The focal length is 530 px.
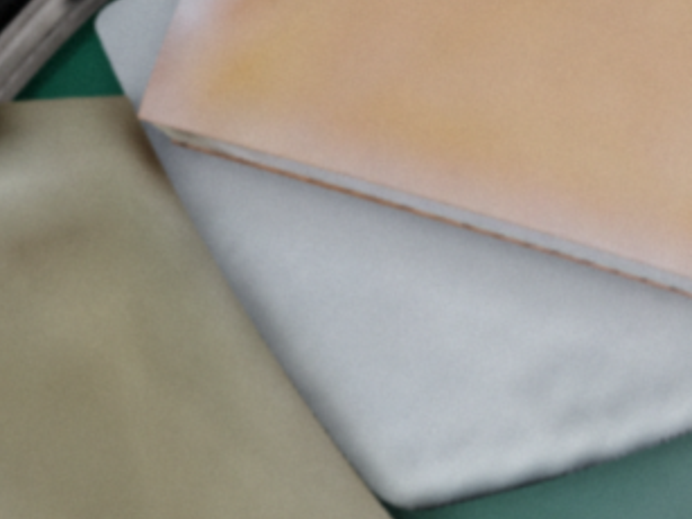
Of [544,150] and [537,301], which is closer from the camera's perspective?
[544,150]

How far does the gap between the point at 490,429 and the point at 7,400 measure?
0.158 metres

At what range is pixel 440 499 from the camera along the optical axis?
0.180 metres

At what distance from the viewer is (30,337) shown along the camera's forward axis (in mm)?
135

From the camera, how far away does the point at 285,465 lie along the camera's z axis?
16.3 cm

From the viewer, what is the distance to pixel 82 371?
13.6cm

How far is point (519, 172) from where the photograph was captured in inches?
6.29

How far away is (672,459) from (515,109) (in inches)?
6.08

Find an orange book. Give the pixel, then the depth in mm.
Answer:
(355,44), 179 mm

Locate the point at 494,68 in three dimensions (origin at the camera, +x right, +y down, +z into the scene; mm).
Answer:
(49, -65, 166)

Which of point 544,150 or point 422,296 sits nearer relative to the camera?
point 544,150

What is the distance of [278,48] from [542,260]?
0.126 meters

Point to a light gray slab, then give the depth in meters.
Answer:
[517,384], 0.180 meters

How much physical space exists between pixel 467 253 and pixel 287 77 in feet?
0.303

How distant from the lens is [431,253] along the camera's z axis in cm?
19.4

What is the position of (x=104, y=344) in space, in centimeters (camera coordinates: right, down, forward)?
(-7.0, 2.4, 14.2)

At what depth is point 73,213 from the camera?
0.171 metres

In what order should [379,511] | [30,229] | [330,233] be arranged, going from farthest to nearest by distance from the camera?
[330,233] → [379,511] → [30,229]

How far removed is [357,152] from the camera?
0.568 feet
